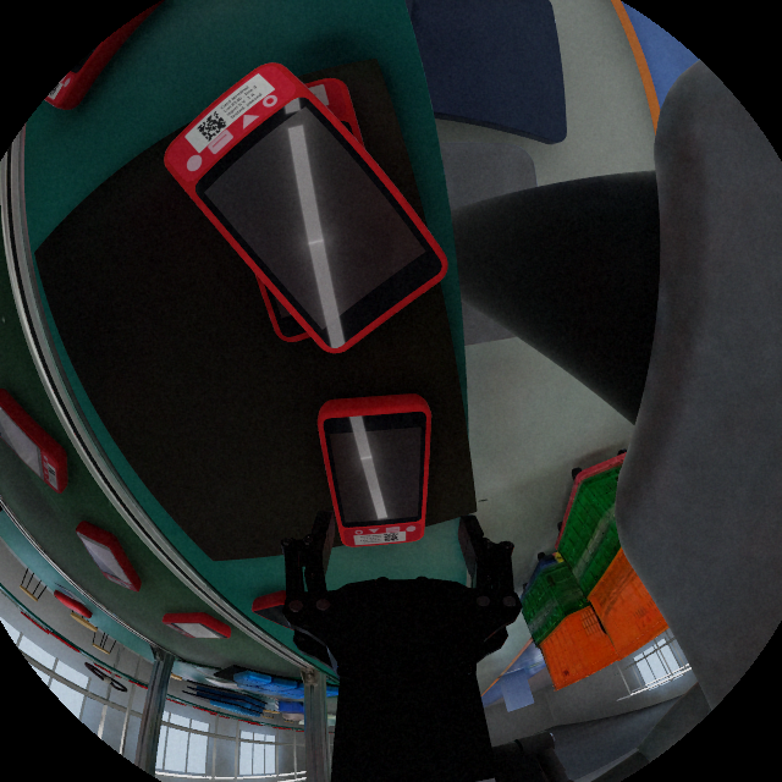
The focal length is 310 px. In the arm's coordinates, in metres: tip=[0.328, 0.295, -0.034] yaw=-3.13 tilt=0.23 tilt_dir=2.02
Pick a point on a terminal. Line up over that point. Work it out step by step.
Terminal: pixel (391, 428)
Spot straight below the gripper: (392, 490)
Offset right in the image ≈ -0.003 m
Offset up in the image ≈ 0.047 m
Image right, in the arm's axes = (cos(yaw), sin(yaw)) = (cos(-3.13), sin(-3.13)) = (-1.000, -0.012)
Image up, in the arm's axes = (-sin(yaw), cos(yaw)) = (0.012, -1.000)
Move = offset right · image right + offset up · image up = -0.003 · (-1.000, -0.012) + 0.047 · (0.012, -1.000) = (0.004, -0.047) m
New position = tip + move = (0.328, 0.295) + (0.004, -0.047) = (0.332, 0.248) m
Distance to move = √(0.004² + (-0.047)²) = 0.047 m
Lined up before moving (within 0.02 m)? 0.047 ≥ 0.02, so no
